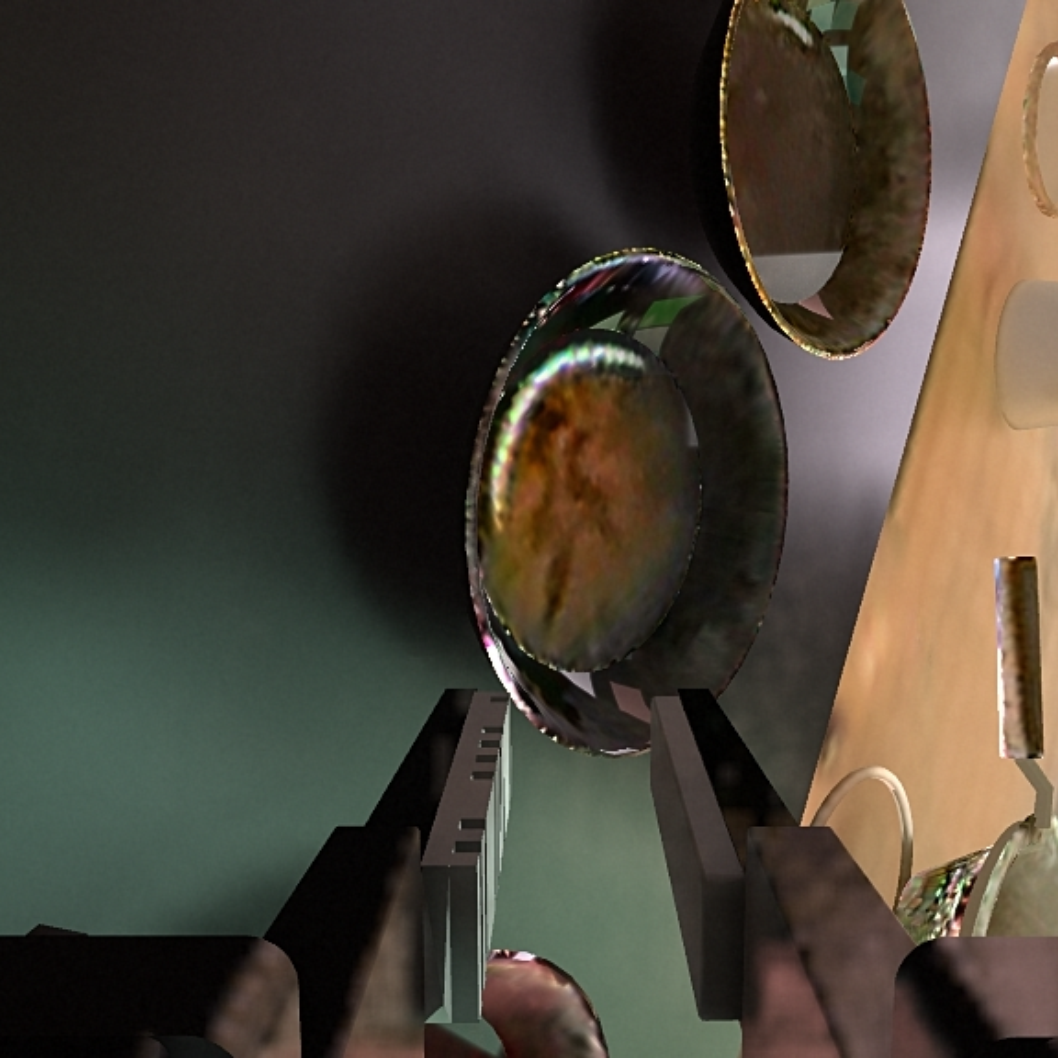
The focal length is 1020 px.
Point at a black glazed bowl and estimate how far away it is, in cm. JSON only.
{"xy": [623, 405], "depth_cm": 18.2}
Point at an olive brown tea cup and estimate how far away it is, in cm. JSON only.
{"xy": [810, 79], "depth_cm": 21.8}
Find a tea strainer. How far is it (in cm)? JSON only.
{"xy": [1027, 888], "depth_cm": 28.5}
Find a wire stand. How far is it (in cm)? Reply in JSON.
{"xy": [906, 814], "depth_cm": 31.6}
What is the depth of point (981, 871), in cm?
25.0
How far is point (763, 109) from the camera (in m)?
0.206
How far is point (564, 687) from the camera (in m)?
0.173
